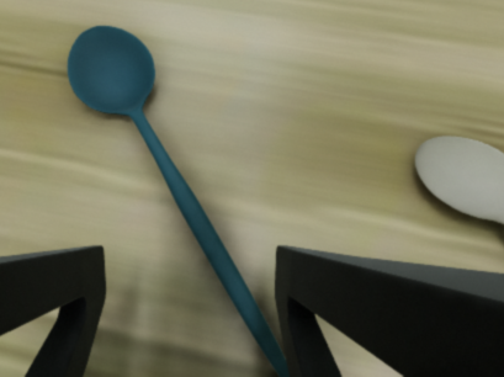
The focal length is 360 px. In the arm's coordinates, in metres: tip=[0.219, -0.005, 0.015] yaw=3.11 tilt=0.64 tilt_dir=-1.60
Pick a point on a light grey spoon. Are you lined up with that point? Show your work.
Light grey spoon: pixel (467, 175)
Where the gripper would land if lowered vertically: (197, 291)
Gap right in the picture ~ 0.109 m
Gap up in the picture ~ 0.041 m
Picture right, in the arm's axes = (cos(yaw), sin(yaw)) = (cos(3.11), sin(3.11)) = (-1.000, 0.032)
Picture up, in the arm's axes = (-sin(yaw), cos(yaw)) = (-0.032, -1.000)
Move = gap right * picture right + gap up * picture up = 0.109 * (-1.000, 0.032) + 0.041 * (-0.032, -1.000) = (-0.110, -0.038) m
Target = tip + move = (0.219, -0.005) + (-0.110, -0.038) = (0.109, -0.043) m
Distance to move = sqrt((-0.110)**2 + (-0.038)**2) = 0.116 m
Lined up (within 0.02 m)? 0.116 >= 0.02, so no
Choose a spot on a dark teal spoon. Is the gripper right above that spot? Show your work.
Dark teal spoon: pixel (109, 80)
Where the gripper would land if lowered vertically: (197, 291)
Gap right in the picture ~ -0.045 m
Gap up in the picture ~ 0.098 m
Picture right, in the arm's axes = (cos(yaw), sin(yaw)) = (cos(3.11), sin(3.11)) = (-1.000, 0.032)
Picture up, in the arm's axes = (-sin(yaw), cos(yaw)) = (-0.032, -1.000)
Move = gap right * picture right + gap up * picture up = -0.045 * (-1.000, 0.032) + 0.098 * (-0.032, -1.000) = (0.042, -0.099) m
Target = tip + move = (0.219, -0.005) + (0.042, -0.099) = (0.261, -0.104) m
Distance to move = sqrt(0.042**2 + (-0.099)**2) = 0.108 m
Lined up (within 0.02 m)? 0.108 >= 0.02, so no
